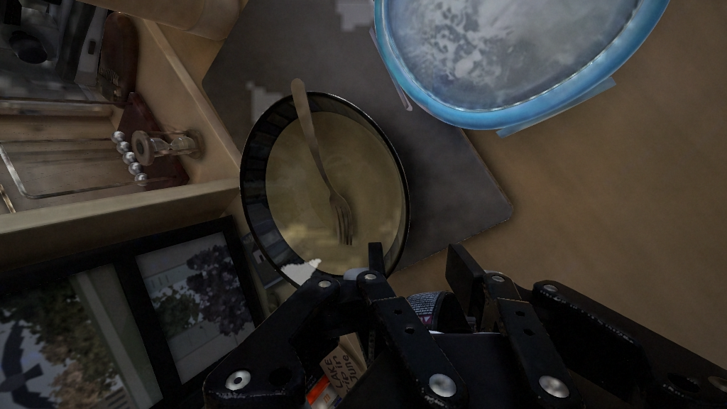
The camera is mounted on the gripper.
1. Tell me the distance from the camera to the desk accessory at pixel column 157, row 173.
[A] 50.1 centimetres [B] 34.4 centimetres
[A] 50.1 centimetres
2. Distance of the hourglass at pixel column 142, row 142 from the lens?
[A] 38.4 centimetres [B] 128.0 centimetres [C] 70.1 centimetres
[A] 38.4 centimetres
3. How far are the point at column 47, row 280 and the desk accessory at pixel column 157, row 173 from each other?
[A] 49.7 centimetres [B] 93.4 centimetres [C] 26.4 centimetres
[C] 26.4 centimetres
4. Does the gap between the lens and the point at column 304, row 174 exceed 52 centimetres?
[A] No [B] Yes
[A] No
